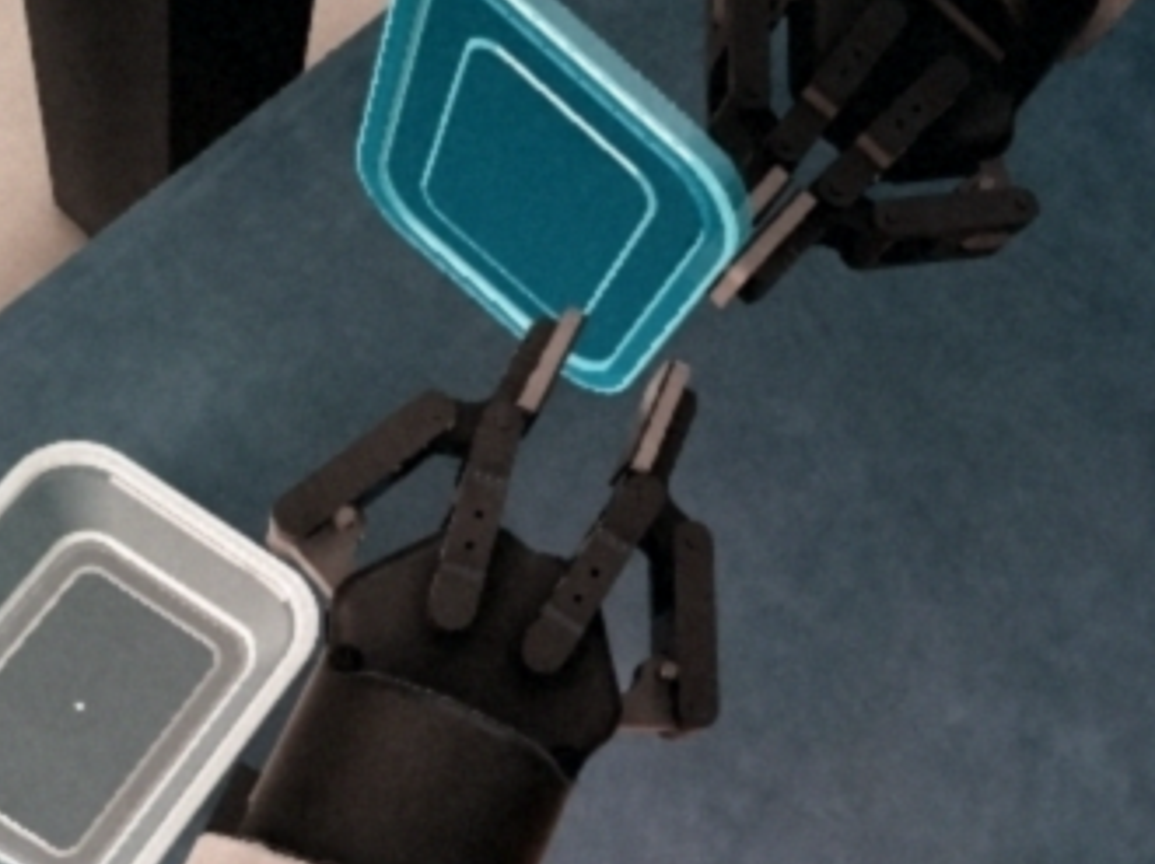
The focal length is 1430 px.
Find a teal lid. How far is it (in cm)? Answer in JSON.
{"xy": [530, 145], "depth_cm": 41.0}
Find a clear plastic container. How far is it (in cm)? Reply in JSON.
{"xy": [71, 613], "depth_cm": 52.3}
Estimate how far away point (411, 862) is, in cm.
33.2
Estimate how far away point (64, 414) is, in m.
0.545
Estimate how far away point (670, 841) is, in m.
0.577
